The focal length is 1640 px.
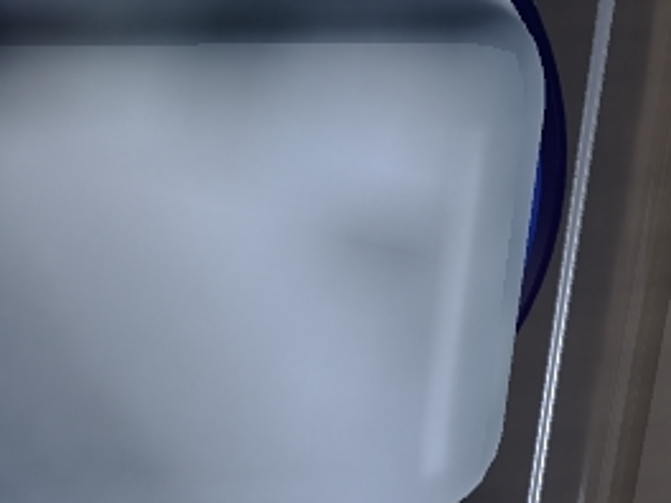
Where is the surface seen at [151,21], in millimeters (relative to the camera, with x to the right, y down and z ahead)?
(-16, -20, 141)

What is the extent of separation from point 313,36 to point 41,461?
47 millimetres

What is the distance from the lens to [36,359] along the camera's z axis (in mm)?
148

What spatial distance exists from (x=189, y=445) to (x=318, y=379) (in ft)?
0.046

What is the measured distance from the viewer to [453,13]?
143mm

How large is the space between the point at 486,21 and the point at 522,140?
0.011 meters

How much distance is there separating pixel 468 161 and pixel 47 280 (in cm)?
3.8

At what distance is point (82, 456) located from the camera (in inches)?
6.01

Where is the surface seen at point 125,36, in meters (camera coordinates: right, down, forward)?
(-0.018, -0.018, 0.140)

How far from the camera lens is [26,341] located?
147mm

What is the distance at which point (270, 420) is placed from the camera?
0.500ft

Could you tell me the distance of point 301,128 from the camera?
141 mm

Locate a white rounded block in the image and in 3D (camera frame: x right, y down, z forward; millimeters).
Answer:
[273,316], at (-6, 6, 148)

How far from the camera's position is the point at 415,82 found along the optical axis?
141 mm

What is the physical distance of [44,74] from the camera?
13.9 centimetres
